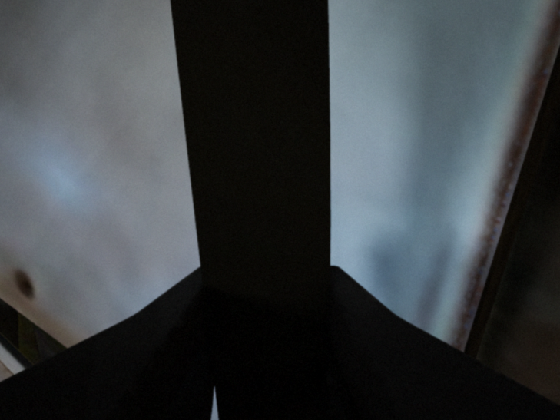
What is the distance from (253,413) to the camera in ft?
0.389

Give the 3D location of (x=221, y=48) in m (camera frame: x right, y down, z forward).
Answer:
(-0.008, -0.022, 0.086)

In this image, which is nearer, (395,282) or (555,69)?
(555,69)

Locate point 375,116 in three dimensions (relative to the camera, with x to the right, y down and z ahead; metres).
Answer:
(0.034, -0.033, 0.224)

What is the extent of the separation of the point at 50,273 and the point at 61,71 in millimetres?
136

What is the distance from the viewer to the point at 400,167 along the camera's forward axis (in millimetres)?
224

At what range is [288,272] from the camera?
10.2 centimetres

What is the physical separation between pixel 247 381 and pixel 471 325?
0.132 meters

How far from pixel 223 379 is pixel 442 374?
57mm

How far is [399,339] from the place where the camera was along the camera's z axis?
0.250ft

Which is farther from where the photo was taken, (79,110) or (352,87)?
(79,110)

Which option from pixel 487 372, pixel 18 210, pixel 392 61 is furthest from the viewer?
pixel 18 210

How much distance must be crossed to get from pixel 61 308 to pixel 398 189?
267 mm

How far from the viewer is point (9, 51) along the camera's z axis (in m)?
0.360

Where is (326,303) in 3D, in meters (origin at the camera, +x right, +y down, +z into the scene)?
(0.008, 0.016, 0.106)

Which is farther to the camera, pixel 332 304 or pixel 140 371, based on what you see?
pixel 332 304

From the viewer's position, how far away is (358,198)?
9.39 inches

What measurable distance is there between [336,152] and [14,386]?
18.7 cm

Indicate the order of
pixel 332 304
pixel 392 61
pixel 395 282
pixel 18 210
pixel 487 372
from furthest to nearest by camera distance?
1. pixel 18 210
2. pixel 395 282
3. pixel 392 61
4. pixel 332 304
5. pixel 487 372

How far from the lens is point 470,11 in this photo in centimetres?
19.4

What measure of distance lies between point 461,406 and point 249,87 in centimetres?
5.1

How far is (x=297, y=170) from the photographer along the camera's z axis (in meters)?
0.094

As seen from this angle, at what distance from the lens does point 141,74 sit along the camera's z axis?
295 millimetres
